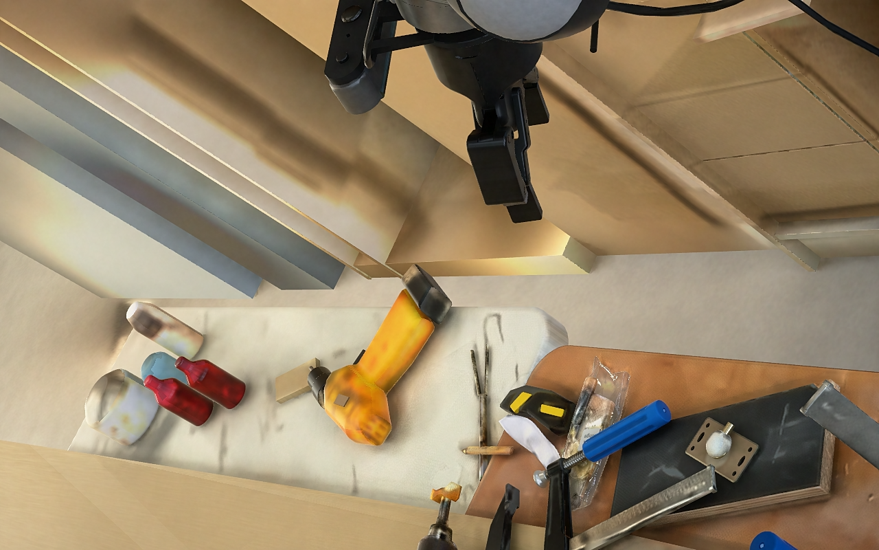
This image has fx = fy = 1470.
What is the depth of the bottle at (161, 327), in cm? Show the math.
Physical span: about 13.4 cm
Opposite edges: (129, 308), (199, 350)
Span in pixels = sqrt((199 - 129)^2 + (350 - 308)^2) = 82 px
Depth = focal length * physical span / span in pixels = 1470 * 13.4 / 82 = 240.2 cm
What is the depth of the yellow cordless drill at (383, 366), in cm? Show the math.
Physical span: about 21.6 cm
Opposite edges: (331, 419), (451, 300)
Span in pixels = sqrt((451 - 331)^2 + (419 - 300)^2) = 169 px
Depth = focal length * physical span / span in pixels = 1470 * 21.6 / 169 = 187.9 cm
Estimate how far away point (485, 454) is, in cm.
167.5
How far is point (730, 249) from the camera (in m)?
2.825
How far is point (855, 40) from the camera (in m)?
1.016
